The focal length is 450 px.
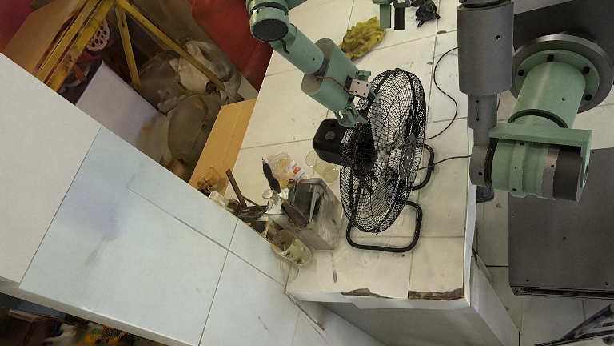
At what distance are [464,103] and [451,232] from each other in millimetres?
444

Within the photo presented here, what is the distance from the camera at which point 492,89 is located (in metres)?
0.628

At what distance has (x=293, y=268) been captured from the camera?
55.87 inches

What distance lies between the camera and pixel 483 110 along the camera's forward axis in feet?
2.176

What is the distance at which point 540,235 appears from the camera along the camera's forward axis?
5.238 feet

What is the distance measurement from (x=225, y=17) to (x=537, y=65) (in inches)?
85.52

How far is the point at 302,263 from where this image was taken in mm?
1388

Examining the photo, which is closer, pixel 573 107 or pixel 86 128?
pixel 573 107

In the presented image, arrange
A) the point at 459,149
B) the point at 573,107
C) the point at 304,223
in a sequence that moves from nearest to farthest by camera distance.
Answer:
the point at 573,107 < the point at 304,223 < the point at 459,149

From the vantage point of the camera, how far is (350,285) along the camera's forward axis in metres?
1.287

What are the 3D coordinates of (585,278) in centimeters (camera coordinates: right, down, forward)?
(91.2, 34.4, 145.9)

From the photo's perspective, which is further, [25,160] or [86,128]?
[86,128]

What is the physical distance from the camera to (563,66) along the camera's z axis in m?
0.732

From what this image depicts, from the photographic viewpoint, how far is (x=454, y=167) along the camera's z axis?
1.315 meters

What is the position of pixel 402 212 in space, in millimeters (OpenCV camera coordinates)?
(284, 118, 1325)

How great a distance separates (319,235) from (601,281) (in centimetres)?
93.6

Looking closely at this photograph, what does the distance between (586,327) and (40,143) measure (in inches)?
56.81
